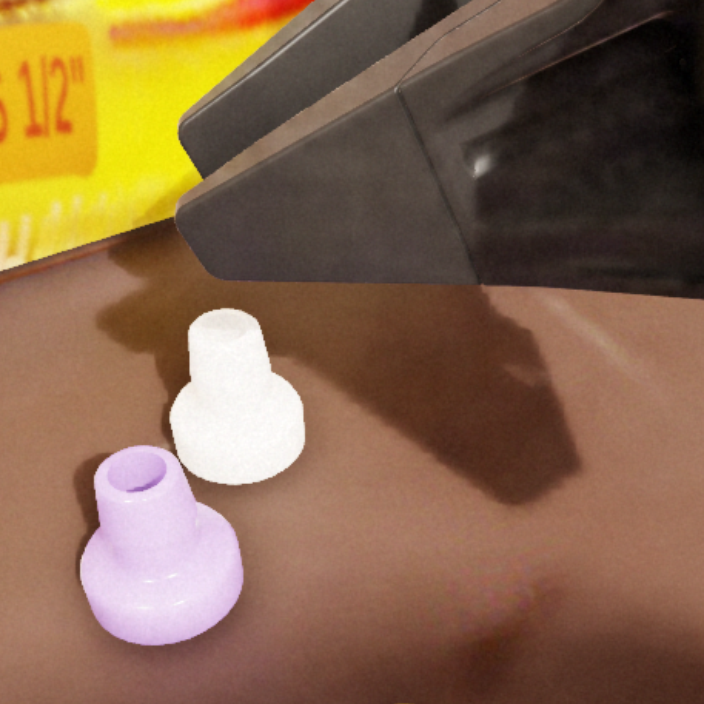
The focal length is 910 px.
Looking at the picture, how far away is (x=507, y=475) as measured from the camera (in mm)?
179

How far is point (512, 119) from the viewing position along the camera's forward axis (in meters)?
0.109

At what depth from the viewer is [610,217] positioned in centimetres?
11.2

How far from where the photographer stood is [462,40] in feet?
0.342

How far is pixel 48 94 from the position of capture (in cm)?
20.0

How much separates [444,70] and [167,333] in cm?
12.5

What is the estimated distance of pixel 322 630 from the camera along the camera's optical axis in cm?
15.2

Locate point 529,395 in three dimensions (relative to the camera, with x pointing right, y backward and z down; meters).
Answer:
(0.039, -0.197, 0.010)

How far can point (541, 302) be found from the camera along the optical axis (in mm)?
224

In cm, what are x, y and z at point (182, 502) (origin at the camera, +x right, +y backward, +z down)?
(-2.5, -14.3, 2.3)

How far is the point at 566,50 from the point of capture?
0.330 ft

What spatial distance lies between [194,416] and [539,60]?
10.0cm

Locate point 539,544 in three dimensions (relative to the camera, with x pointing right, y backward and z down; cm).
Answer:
(3.5, -16.4, 3.6)

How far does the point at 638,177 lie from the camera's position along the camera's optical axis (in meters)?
0.113

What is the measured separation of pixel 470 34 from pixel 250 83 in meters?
0.049
